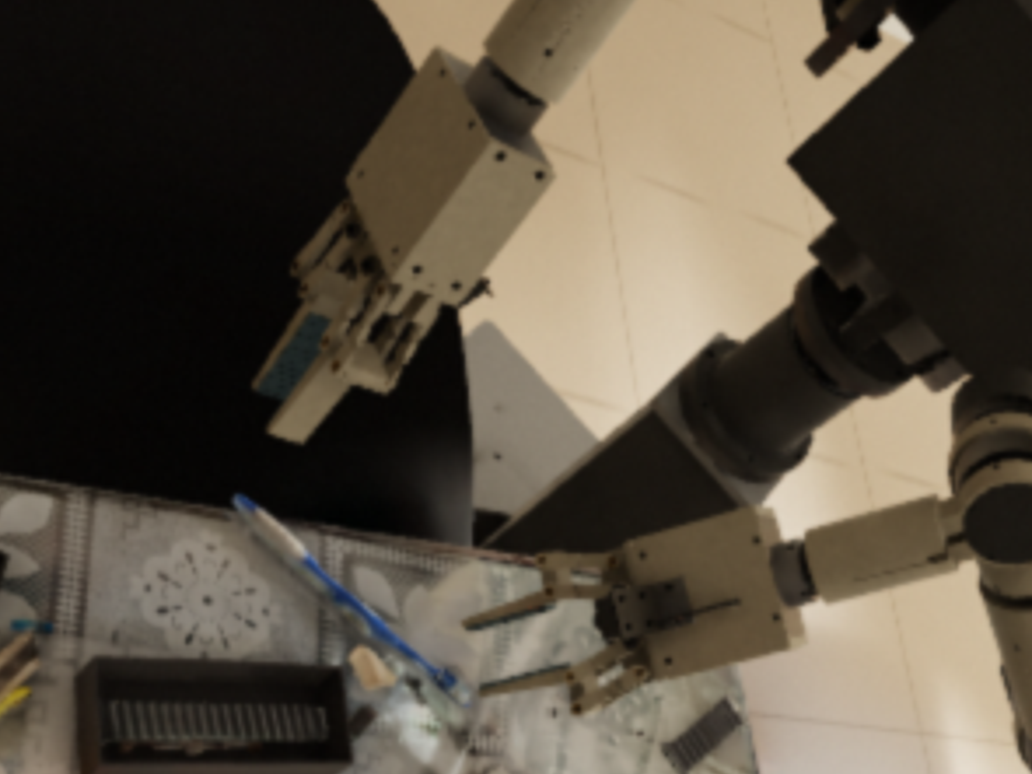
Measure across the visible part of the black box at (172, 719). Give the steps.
True size ≈ 15.3 cm
Opposite edges: (76, 719), (348, 719)
Size in pixels = 348 - 76 = 272 px
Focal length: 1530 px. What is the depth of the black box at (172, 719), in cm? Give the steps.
Depth = focal length * true size / size in pixels = 1530 * 15.3 / 272 = 86.1 cm
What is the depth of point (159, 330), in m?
1.313
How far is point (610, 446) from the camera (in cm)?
141.0
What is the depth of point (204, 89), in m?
1.186
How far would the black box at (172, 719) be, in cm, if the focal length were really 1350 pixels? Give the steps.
Depth = focal length * true size / size in pixels = 1350 * 15.3 / 272 = 75.9 cm
